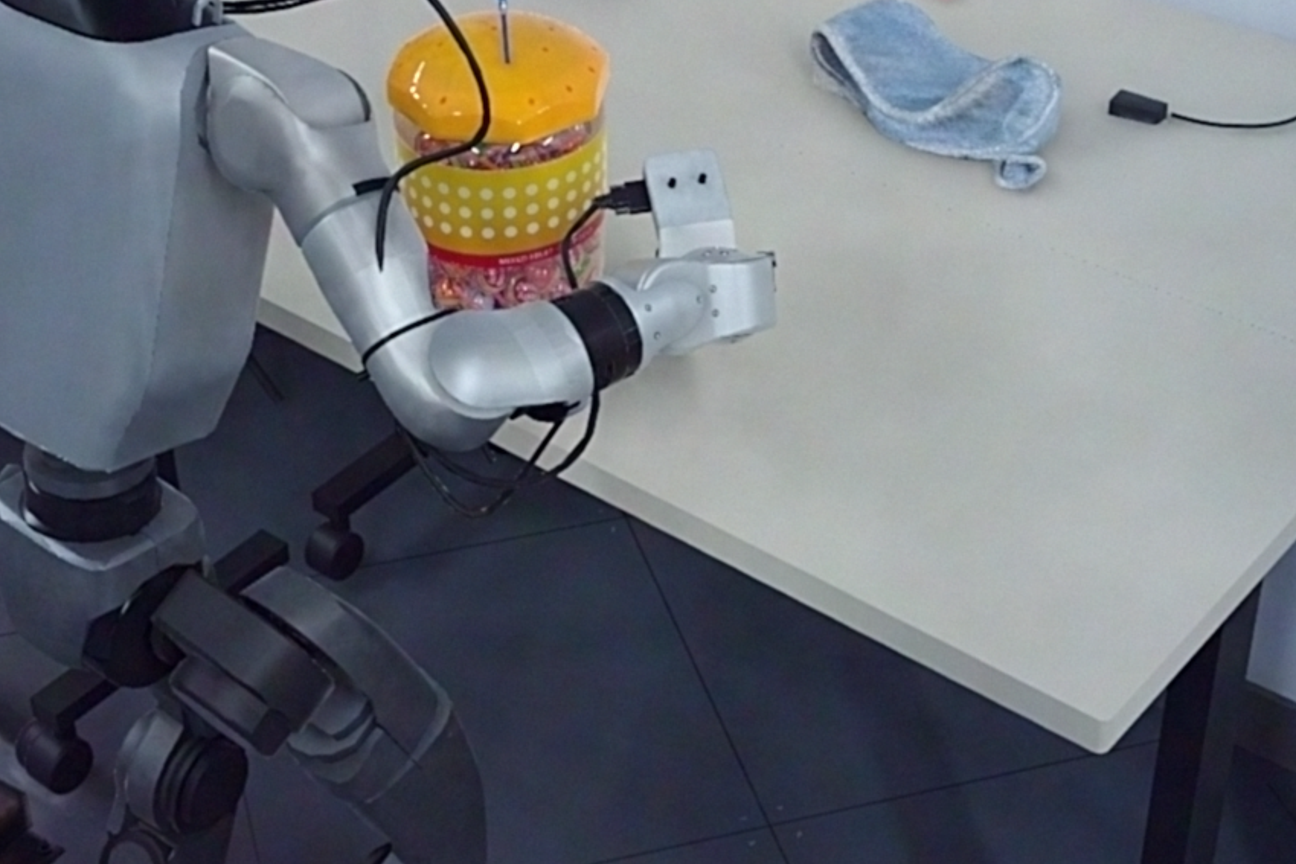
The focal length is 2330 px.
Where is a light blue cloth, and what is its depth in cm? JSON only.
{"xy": [909, 83], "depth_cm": 188.7}
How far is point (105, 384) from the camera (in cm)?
142.3
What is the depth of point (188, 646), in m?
1.53
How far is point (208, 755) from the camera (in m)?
1.86
